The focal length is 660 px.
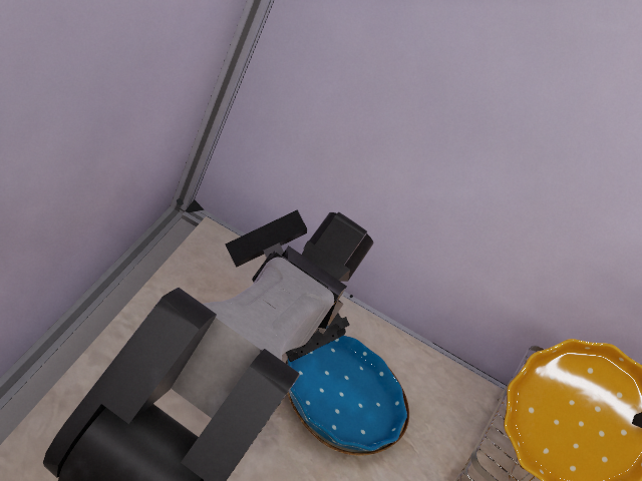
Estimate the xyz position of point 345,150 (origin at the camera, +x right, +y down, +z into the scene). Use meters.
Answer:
(0.040, -0.145, 1.074)

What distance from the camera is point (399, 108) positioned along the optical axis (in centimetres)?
100.7

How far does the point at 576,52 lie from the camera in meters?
0.89

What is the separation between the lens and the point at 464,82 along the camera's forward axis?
37.65 inches

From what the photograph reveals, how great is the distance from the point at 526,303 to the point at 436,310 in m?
0.15

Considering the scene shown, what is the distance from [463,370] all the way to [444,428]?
143mm

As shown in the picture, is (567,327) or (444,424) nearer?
(444,424)

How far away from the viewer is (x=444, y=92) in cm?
97.3

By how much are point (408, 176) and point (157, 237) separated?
43.9 cm

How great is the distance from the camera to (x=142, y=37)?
0.69 m

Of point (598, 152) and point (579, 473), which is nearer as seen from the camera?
point (579, 473)

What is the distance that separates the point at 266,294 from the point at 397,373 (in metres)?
0.64

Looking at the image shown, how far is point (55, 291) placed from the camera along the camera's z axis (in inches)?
34.34

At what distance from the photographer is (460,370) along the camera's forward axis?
1.14 meters

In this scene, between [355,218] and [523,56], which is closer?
[523,56]

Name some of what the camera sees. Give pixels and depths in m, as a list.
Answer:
- metal wire dish rack (488, 476): 0.850 m

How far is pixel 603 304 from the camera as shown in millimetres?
1080

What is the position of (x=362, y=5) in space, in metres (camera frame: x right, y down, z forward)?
(0.059, -0.334, 0.942)
